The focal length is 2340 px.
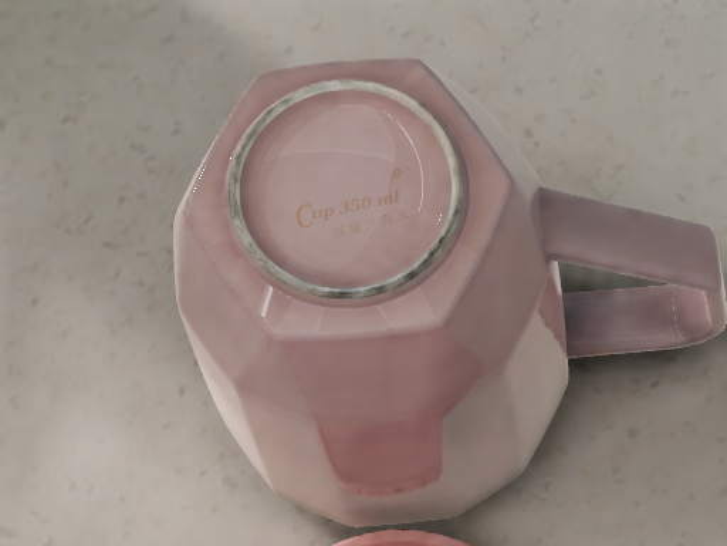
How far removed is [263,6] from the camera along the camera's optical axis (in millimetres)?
591

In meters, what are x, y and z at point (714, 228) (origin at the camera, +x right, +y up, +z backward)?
(0.084, 0.011, -0.561)

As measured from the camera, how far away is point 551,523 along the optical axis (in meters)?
0.540

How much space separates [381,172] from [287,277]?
0.096ft

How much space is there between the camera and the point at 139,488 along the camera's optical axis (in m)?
0.552

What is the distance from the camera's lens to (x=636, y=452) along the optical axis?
544 millimetres

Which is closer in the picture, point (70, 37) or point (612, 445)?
point (612, 445)

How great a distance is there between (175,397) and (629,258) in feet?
0.422

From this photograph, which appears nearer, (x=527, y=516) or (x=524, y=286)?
(x=524, y=286)

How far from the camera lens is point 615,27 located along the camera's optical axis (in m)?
0.580

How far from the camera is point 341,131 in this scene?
459mm

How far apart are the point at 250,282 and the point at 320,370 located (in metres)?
0.022

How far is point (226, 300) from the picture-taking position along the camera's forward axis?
455 mm

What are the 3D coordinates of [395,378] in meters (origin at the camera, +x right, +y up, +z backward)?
(0.006, -0.021, -0.456)

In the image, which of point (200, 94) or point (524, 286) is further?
point (200, 94)

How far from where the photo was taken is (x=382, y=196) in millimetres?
454

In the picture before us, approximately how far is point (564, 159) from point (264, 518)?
0.372ft
